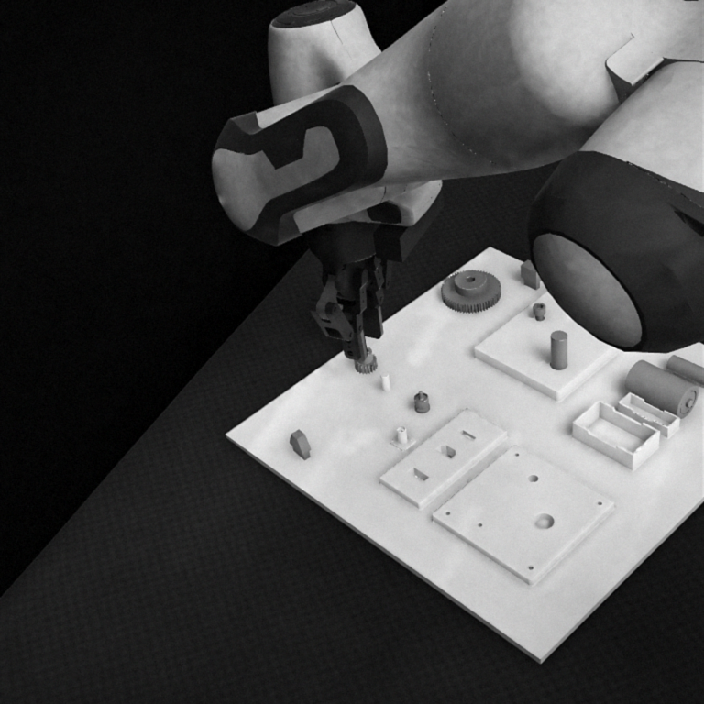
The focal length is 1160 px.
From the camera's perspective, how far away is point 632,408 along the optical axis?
1070mm

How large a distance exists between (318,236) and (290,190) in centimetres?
23.5

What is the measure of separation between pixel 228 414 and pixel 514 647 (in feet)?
1.254

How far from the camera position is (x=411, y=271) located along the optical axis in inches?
50.50

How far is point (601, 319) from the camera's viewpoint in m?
0.521

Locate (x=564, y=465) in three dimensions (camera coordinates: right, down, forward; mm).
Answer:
(188, 100, 1026)

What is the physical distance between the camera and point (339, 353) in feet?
3.874

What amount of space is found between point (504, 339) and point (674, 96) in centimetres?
63.8

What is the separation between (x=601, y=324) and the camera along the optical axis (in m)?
0.524

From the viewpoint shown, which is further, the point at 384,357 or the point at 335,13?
the point at 384,357

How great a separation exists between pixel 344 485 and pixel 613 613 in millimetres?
263

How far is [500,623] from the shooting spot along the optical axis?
0.906m

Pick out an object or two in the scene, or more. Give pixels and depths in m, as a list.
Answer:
- thick grey cylinder (665, 391): 1.041 m
- thin grey rod (680, 367): 1.087 m
- large grey gear (467, 298): 1.208 m
- grey peg (557, 339): 1.081 m

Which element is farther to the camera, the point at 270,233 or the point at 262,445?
the point at 262,445

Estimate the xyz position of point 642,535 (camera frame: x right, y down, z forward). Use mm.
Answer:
(239, 151, 955)

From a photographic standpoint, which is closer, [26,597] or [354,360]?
[26,597]

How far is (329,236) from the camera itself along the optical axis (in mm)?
1015

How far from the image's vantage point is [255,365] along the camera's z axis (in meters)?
1.189
